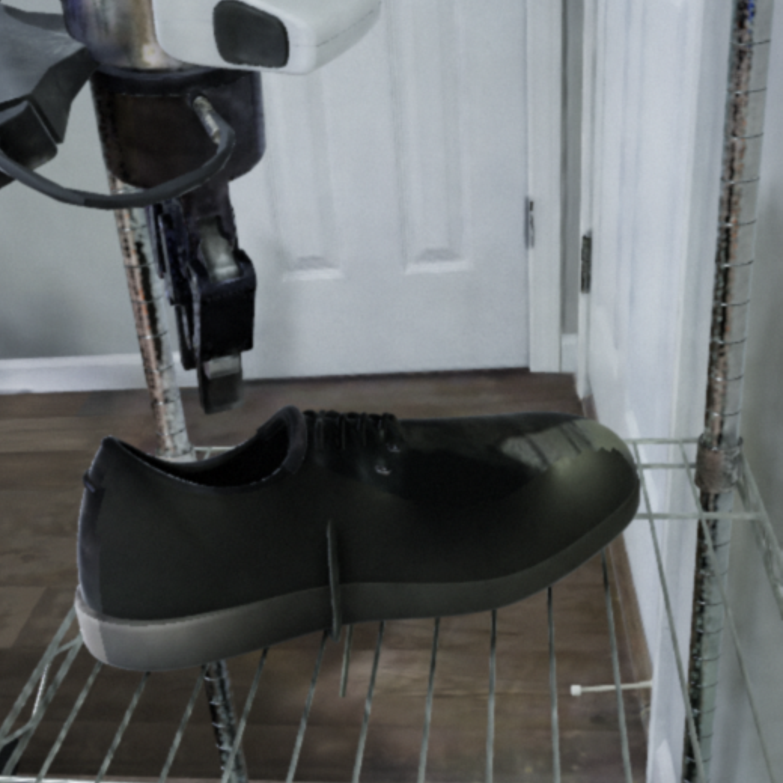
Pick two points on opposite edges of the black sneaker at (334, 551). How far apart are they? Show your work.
Real size ~ 27.7 cm
Edge pixels: (78, 545), (591, 557)
Size in pixels = sqrt((591 - 78)**2 + (557 - 545)**2) = 513 px
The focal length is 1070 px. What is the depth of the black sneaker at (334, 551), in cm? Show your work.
Distance = focal length * real size / size in pixels = 1070 * 27.7 / 513 = 57.8 cm
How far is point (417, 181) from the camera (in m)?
2.077
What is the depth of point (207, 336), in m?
0.489
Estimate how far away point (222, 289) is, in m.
0.464
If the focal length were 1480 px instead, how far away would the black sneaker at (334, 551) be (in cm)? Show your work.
Distance = focal length * real size / size in pixels = 1480 * 27.7 / 513 = 79.9 cm
